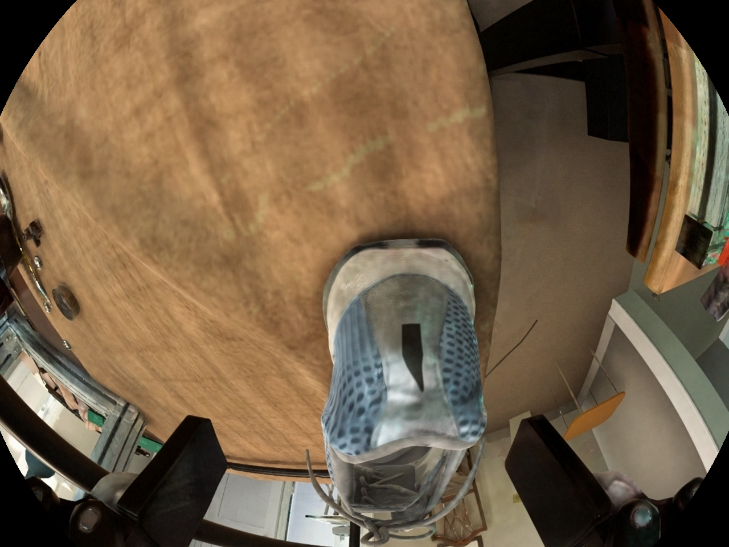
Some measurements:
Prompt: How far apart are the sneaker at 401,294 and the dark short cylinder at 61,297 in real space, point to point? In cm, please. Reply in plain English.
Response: The 3D distance between the sneaker at 401,294 and the dark short cylinder at 61,297 comes to 37.7 cm.

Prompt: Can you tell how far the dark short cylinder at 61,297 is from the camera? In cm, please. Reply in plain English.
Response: The depth of the dark short cylinder at 61,297 is 17.6 cm.

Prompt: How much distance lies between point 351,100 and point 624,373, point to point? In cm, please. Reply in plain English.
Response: The 3D distance between point 351,100 and point 624,373 comes to 193.0 cm.

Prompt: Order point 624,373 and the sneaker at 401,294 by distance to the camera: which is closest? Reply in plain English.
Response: Looking at point 624,373 and the sneaker at 401,294, the camera sits closer to the sneaker at 401,294.

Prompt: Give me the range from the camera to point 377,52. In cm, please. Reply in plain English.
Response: The estimated depth of point 377,52 from the camera is 9.0 cm.

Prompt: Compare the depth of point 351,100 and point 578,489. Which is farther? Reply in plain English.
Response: When point 351,100 and point 578,489 are compared by camera distance, the farther is point 351,100.

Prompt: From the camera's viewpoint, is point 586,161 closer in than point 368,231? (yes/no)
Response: No.

